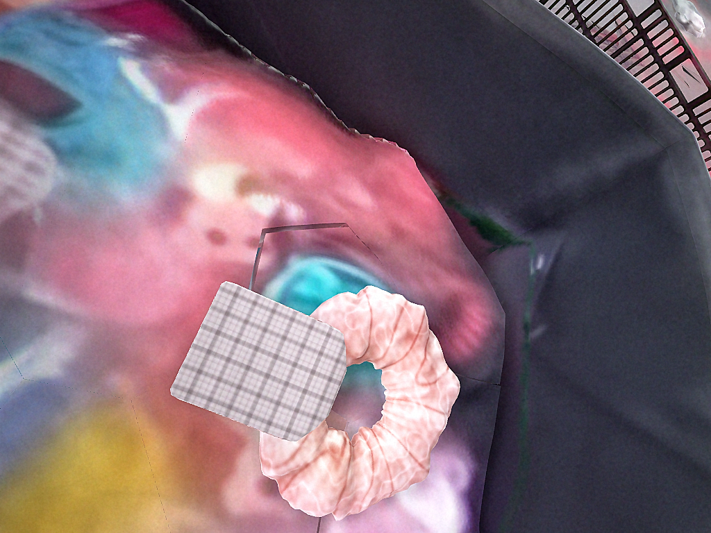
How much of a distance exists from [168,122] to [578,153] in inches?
7.12

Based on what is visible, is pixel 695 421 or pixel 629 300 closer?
pixel 695 421

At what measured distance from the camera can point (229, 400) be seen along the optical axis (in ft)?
0.52

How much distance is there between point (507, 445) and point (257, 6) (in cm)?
24.3

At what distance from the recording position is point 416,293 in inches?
8.39

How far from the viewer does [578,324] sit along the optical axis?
8.85 inches

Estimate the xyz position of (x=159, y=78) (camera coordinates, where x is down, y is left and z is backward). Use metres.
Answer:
(-0.072, 0.075, -0.180)

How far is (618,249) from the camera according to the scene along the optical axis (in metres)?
0.22

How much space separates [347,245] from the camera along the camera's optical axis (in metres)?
0.20

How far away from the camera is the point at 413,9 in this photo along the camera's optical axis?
0.650ft

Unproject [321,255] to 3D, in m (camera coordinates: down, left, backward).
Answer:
(-0.005, 0.014, -0.196)

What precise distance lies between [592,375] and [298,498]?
5.42 inches

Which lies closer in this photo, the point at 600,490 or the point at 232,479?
the point at 232,479

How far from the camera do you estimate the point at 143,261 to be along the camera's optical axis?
17.2 centimetres

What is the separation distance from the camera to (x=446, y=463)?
0.693 ft

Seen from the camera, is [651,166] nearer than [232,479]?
No

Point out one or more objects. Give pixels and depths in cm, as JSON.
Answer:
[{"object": "black plastic crate", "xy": [653, 9], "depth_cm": 64.7}, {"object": "plaid rounded square", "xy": [287, 352], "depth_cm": 16.4}]

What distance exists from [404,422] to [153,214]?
12.2cm
